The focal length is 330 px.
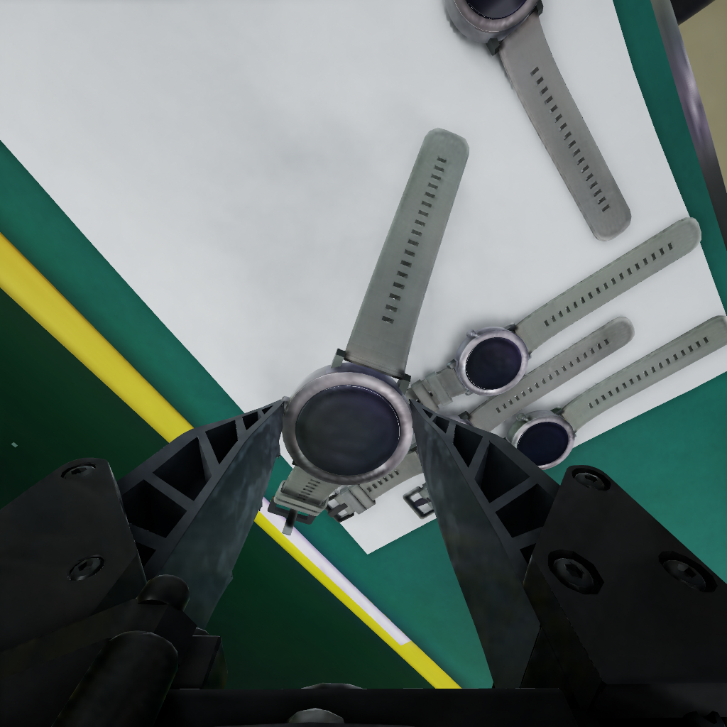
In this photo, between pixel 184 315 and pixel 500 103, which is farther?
pixel 184 315

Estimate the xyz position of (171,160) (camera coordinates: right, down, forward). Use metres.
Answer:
(-0.108, -0.114, 0.183)

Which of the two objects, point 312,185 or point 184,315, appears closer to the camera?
point 312,185

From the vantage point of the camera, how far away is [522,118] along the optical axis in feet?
0.59

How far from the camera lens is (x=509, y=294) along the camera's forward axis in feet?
0.70

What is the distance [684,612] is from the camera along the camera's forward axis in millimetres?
37

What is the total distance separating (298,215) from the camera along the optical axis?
194mm

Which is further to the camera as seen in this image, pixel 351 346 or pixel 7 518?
pixel 351 346

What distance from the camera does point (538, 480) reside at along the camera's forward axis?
2.63 inches

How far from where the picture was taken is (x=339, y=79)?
17.3 cm

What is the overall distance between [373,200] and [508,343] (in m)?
0.12

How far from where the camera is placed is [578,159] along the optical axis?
0.18 m

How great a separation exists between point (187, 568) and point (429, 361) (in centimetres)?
19.1

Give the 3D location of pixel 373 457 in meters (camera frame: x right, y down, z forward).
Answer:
(0.004, 0.034, 0.118)

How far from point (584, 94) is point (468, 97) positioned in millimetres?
64

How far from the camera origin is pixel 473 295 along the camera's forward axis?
0.696ft

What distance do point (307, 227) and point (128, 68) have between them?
0.12 m
